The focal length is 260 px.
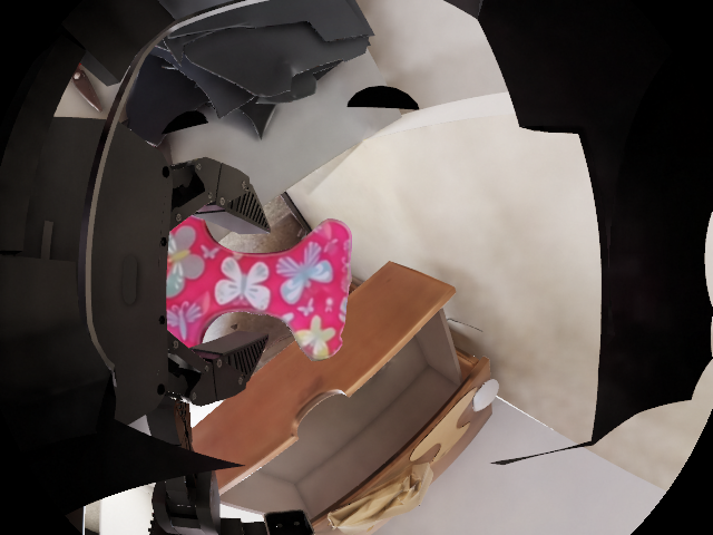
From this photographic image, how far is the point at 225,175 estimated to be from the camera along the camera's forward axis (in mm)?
125

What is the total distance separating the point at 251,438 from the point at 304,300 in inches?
9.45

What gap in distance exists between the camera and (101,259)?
0.140 feet

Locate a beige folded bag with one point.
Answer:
(411, 494)

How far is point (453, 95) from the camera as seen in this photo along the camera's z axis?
1.138 feet

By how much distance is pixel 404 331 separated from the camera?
0.353 metres

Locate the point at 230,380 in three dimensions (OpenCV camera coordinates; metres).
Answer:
(-0.071, 0.064, 0.128)

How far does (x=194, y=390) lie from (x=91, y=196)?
0.110m

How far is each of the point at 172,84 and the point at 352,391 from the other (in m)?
0.454

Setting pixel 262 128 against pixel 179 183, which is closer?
pixel 179 183

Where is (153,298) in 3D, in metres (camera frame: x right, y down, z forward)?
(-0.061, 0.009, 0.062)

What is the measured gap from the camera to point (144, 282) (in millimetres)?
58

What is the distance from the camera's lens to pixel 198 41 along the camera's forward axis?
15.2cm

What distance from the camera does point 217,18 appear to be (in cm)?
14.6

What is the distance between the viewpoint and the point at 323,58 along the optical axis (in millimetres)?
233

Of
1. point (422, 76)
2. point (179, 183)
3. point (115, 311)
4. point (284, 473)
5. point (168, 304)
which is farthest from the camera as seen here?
point (284, 473)

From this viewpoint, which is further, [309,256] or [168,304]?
[309,256]

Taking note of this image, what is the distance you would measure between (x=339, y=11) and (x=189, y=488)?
52.5 cm

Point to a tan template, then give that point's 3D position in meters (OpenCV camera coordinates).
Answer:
[445, 436], at (0.197, 0.375, 0.482)
